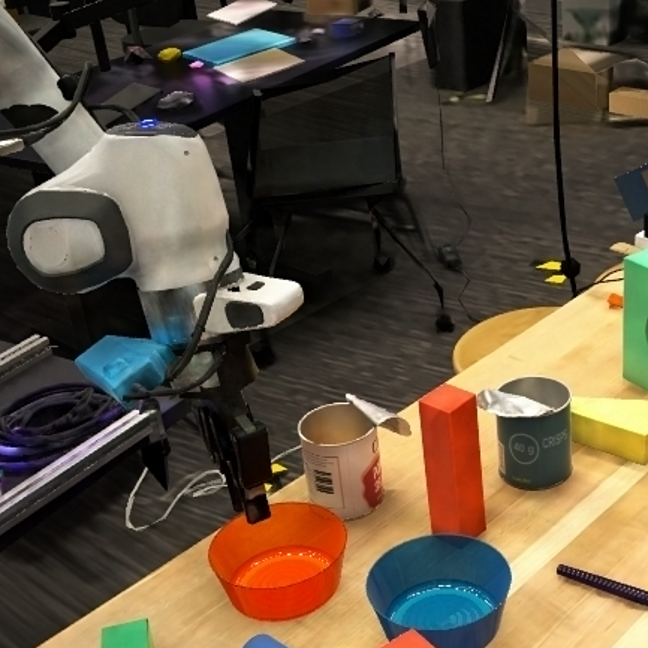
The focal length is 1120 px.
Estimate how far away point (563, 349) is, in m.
1.353
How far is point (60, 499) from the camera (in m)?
1.284
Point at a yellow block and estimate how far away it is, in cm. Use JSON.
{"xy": [617, 431], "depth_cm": 113.2}
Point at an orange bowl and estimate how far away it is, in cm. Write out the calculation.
Location: (297, 535)
Edges: (220, 582), (346, 540)
Span in the image = √((346 − 220)² + (582 − 540)²) = 133 px
Actual span ≈ 11.6 cm
Depth = focal length × actual span ÷ span in the image = 1120 × 11.6 ÷ 133 = 97.7 cm
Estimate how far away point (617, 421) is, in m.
1.137
